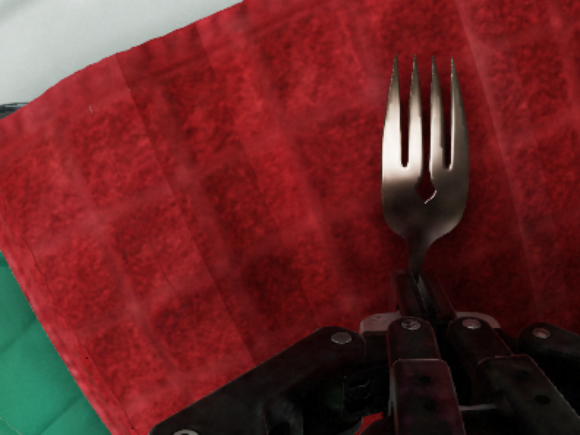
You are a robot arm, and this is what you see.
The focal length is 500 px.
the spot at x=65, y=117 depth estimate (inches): 6.0
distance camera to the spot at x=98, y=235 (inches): 6.4
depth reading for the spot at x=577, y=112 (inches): 6.2
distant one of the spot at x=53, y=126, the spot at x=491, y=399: spot at x=53, y=126
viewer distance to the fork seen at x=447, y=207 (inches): 5.6
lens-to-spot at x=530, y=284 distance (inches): 6.9
